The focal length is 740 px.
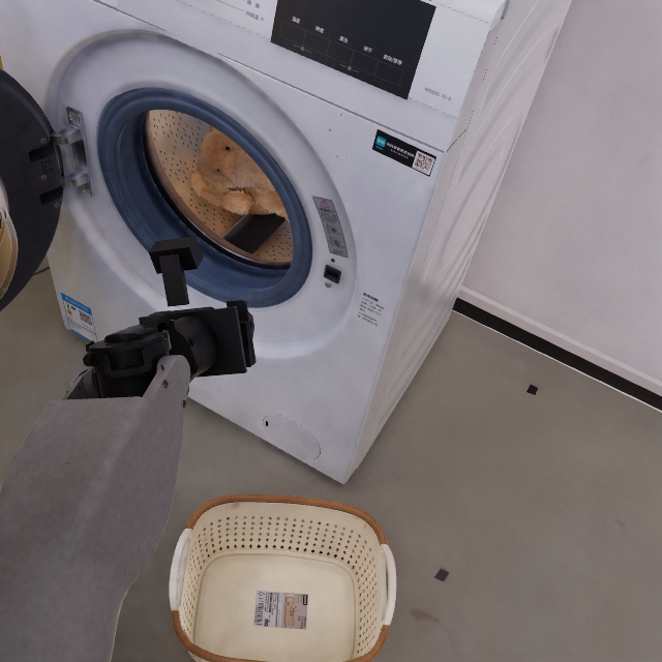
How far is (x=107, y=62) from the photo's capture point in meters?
0.885

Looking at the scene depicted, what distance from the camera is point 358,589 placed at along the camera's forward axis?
114.8 centimetres

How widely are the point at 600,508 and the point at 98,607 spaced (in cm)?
104.7

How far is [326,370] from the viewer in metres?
1.044

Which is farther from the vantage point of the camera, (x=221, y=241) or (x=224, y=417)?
(x=224, y=417)

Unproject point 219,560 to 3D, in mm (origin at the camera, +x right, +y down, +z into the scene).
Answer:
(-174, 359, 1162)

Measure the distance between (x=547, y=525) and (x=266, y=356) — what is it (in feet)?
1.916

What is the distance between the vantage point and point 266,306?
1052 millimetres

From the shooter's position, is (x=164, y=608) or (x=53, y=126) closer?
(x=53, y=126)

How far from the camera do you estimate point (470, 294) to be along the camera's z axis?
1.508m

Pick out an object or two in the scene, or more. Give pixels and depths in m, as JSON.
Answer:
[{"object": "cream laundry basket", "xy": [304, 621], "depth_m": 1.113}]

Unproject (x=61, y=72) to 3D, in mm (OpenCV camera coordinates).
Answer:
(-336, -322, 926)

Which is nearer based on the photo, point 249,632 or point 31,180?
point 31,180

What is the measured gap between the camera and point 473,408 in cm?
141.6

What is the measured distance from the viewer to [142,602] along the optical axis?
1.110 meters

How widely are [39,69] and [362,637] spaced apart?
891 millimetres

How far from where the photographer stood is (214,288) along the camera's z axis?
107.8 cm

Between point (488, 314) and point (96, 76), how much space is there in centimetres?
92.0
